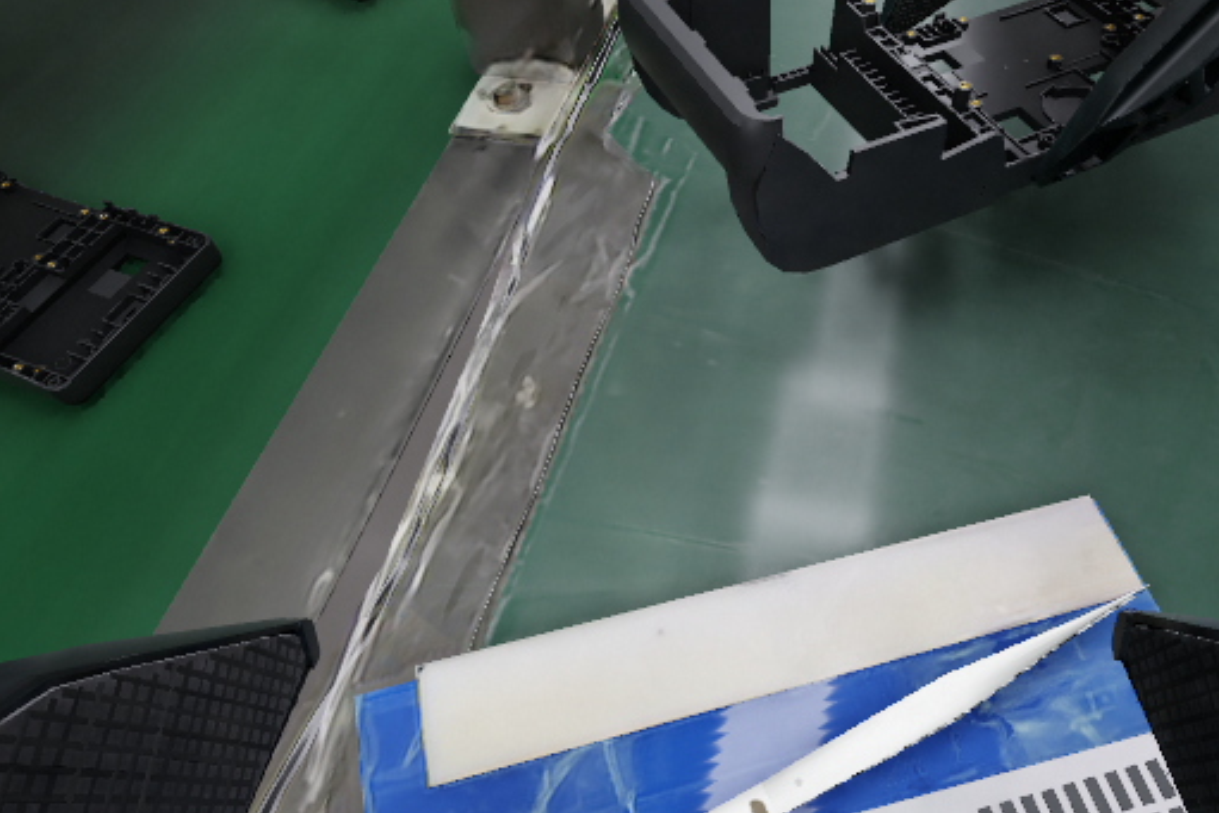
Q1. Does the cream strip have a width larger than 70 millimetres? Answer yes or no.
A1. No

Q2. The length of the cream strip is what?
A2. 192 millimetres

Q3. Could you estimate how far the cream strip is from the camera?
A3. 207 millimetres

